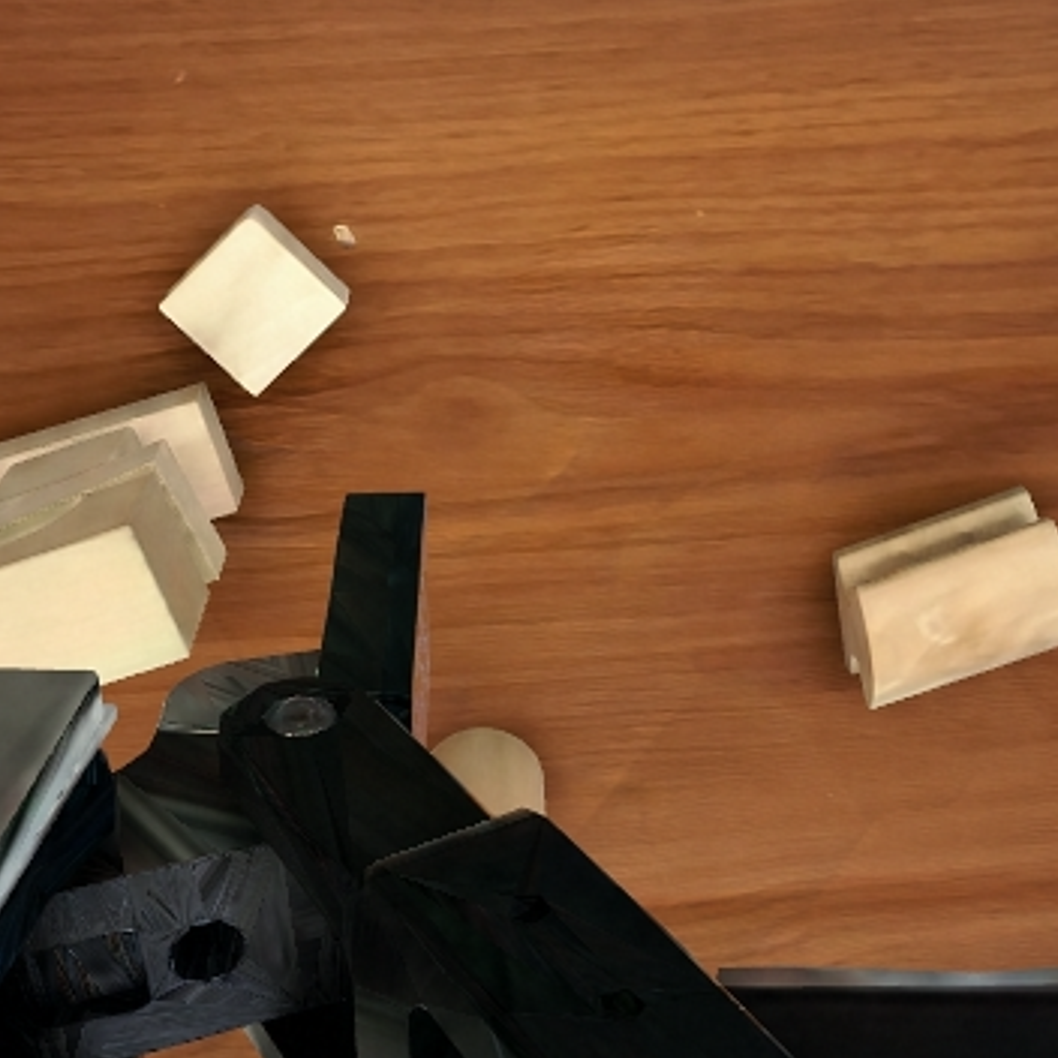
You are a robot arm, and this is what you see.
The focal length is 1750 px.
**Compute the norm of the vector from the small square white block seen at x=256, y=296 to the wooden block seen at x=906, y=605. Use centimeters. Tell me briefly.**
16.1 centimeters or so.

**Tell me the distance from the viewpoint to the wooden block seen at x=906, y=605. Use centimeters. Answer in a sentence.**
The wooden block seen at x=906, y=605 sits about 39.7 centimeters away.

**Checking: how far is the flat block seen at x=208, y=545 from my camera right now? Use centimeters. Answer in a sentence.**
The depth is 36.3 centimeters.

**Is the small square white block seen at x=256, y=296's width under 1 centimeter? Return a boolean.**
False

